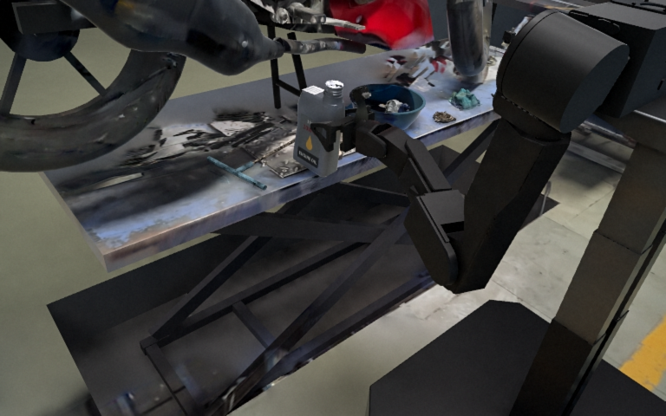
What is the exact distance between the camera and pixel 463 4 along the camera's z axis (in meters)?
1.485

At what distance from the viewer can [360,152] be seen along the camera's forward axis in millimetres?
1073

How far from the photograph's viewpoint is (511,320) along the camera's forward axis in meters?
1.393

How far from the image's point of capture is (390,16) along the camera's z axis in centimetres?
131.9

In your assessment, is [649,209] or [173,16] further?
[173,16]

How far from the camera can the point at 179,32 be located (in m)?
0.876

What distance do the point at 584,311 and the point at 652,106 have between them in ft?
1.193

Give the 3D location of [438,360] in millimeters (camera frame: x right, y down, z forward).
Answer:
(267, 388, 1262)

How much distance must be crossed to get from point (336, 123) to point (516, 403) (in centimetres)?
71.5

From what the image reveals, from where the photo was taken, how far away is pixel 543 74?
590 millimetres

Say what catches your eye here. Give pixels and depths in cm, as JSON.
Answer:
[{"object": "teal rag", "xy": [464, 102], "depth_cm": 161.0}, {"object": "grey checker plate", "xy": [284, 165], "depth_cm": 124.6}]

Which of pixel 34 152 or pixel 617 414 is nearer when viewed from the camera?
pixel 34 152

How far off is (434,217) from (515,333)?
660mm

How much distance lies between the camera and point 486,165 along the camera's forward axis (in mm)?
732

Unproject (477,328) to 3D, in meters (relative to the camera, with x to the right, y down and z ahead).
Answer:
(0.395, 0.329, 1.361)

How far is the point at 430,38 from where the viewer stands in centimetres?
149.3

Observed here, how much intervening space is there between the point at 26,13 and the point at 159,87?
30.5 cm
